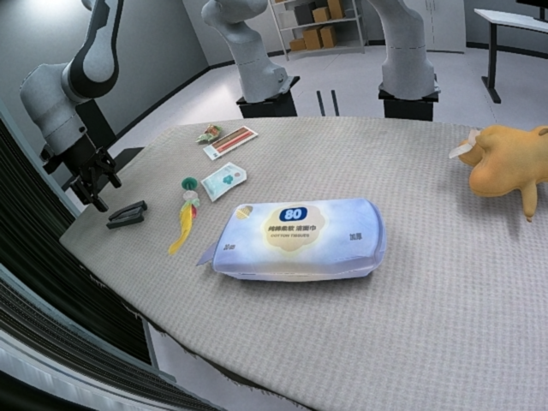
Say how far the card located at (223, 146) is from the black stapler located at (134, 217). (in centimetres) Round it.
30 centimeters
Say how far point (512, 303) is from the pale purple tissue pack located at (247, 231). (in centimetres) Round it.
37 centimeters
Say how far point (282, 338) is from the yellow feather shuttlecock toy located at (187, 212). (in centimetres) Round it.
33 centimeters
Say how far the white green packet located at (229, 174) is from the yellow plush toy located at (527, 167). (in centimetres) Round it.
55 centimeters
Say how far point (229, 181) is from point (420, 134). (in centimetres) Round it.
43 centimeters
Say how far point (97, 250) is from point (304, 358). (in centimetres) Round it.
55 centimeters
quick check: the black stapler located at (134, 217) or the yellow plush toy located at (527, 167) closer to cam?
the yellow plush toy
